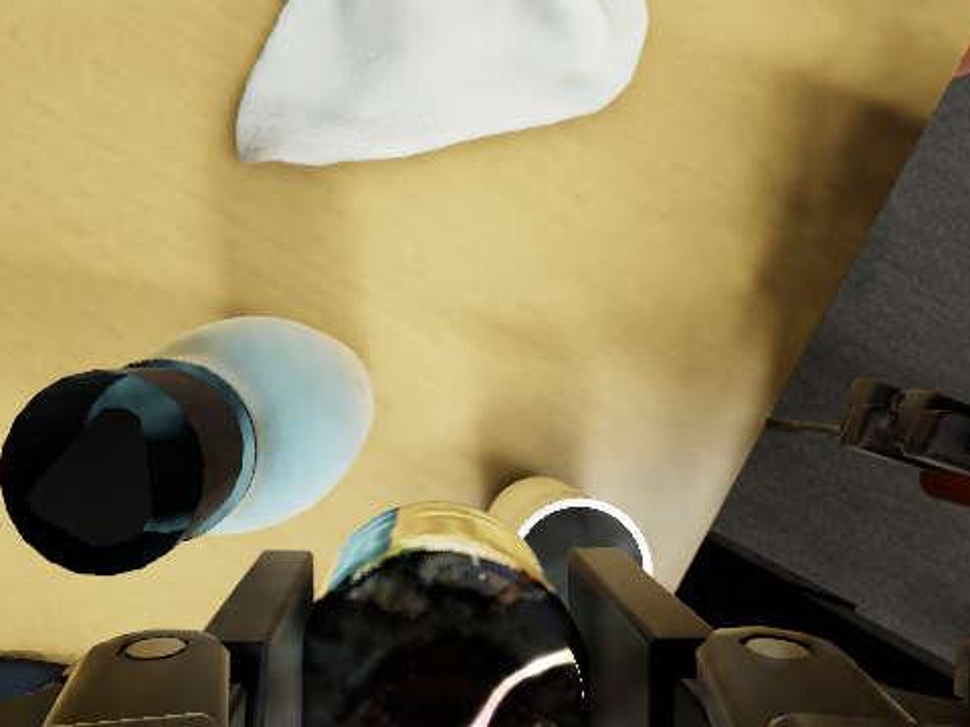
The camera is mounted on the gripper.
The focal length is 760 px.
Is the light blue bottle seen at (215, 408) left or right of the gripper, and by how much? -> Around 38 mm left.
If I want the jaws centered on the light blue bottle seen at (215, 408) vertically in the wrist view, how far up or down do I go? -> Around 29 mm up, I think.
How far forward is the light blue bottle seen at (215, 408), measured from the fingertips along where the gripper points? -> Close to 30 mm.
